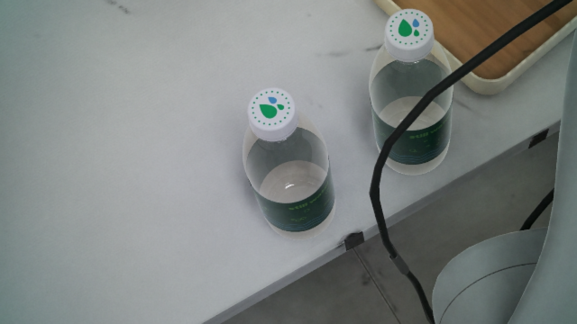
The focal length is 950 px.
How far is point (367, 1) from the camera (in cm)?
84.7
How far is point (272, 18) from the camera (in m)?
0.852
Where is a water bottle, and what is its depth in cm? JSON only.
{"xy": [283, 187], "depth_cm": 65.3}
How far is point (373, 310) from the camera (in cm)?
127.5
